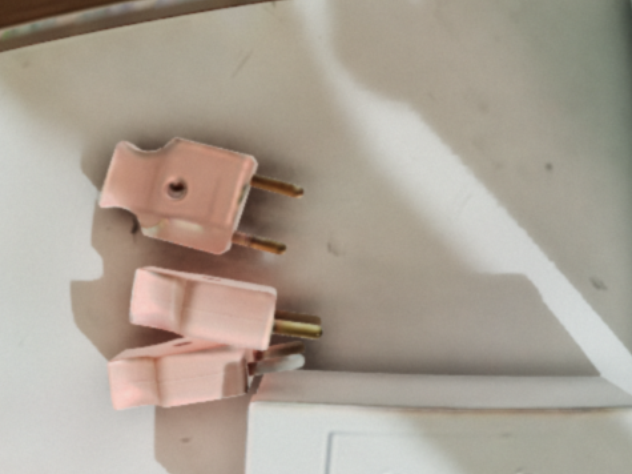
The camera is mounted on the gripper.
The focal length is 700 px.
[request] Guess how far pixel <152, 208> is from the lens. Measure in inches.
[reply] Roughly 8.3 inches from the viewpoint.
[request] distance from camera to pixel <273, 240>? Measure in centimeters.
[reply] The depth is 21.8 centimeters.
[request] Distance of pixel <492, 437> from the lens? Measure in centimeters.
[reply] Approximately 18.7 centimeters.
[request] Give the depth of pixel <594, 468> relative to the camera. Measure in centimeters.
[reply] Looks like 18.7 centimeters.
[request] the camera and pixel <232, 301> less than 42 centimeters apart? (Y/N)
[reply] Y
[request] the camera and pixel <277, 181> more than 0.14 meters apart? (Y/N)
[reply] Y
